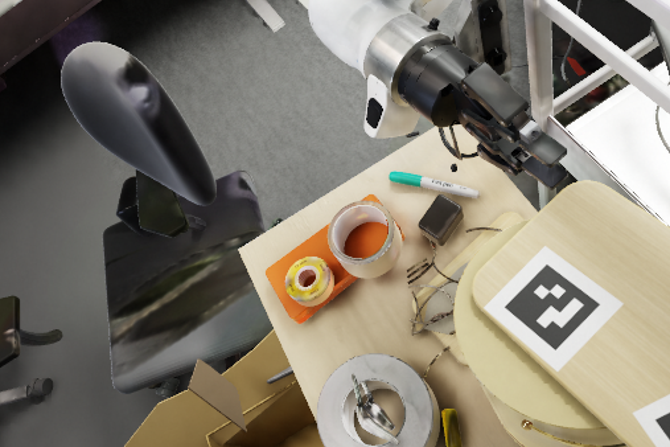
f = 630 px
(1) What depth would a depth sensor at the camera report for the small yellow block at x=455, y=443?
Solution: 73.9 cm
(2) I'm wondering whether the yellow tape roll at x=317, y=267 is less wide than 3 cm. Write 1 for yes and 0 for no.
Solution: 0
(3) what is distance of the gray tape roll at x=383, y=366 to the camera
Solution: 77.9 cm
